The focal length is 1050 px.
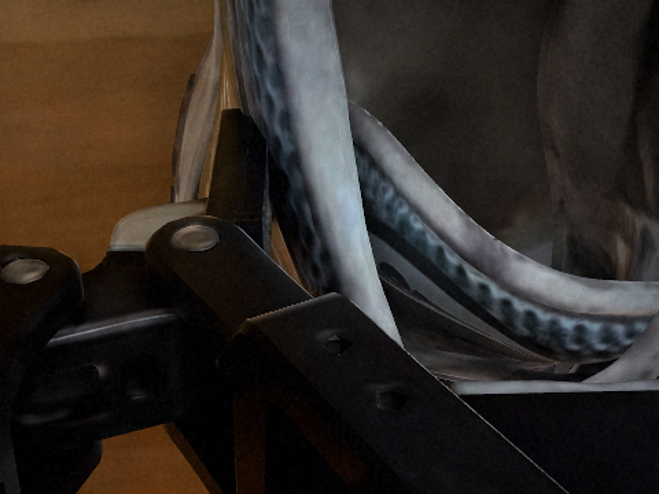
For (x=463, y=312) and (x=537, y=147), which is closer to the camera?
(x=463, y=312)

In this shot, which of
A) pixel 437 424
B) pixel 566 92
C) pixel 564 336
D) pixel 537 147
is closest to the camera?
pixel 437 424

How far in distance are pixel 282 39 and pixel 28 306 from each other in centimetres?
4.8

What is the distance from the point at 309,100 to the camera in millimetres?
135

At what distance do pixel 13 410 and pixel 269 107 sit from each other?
0.05 metres

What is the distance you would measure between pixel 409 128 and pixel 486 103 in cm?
1.8

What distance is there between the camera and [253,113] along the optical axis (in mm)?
150

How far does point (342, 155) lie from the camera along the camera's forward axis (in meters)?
0.14

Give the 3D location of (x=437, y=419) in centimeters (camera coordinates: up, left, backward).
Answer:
(-1.4, -0.9, -8.6)

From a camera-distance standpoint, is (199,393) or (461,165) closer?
(199,393)

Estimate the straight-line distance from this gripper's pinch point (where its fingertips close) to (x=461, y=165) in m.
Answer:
0.07

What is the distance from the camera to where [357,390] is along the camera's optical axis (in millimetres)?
89

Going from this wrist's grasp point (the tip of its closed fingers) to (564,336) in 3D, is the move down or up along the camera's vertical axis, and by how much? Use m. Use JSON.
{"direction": "down", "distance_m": 0.028}

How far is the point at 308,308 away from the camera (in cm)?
10.0

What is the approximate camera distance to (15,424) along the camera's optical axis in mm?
116

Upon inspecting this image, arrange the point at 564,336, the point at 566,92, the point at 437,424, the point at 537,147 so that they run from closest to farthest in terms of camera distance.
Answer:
the point at 437,424
the point at 564,336
the point at 566,92
the point at 537,147

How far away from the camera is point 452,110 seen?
229mm

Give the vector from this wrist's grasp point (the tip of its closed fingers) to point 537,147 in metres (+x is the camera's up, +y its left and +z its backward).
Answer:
(0.006, -0.024, -0.069)

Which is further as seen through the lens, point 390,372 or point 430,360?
point 430,360

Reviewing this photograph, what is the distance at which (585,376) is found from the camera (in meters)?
0.16

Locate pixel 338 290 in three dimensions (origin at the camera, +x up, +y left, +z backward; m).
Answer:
(-0.006, -0.001, -0.142)

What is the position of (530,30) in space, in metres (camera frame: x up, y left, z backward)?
(0.043, -0.040, -0.211)

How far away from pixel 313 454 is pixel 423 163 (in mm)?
145

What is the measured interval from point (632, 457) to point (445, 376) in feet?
0.23

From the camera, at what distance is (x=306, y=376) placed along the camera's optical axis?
0.09m

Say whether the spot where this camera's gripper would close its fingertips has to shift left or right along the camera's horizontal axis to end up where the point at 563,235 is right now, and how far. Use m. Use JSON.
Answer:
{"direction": "right", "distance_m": 0.034}

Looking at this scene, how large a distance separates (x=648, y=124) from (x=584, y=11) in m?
0.04
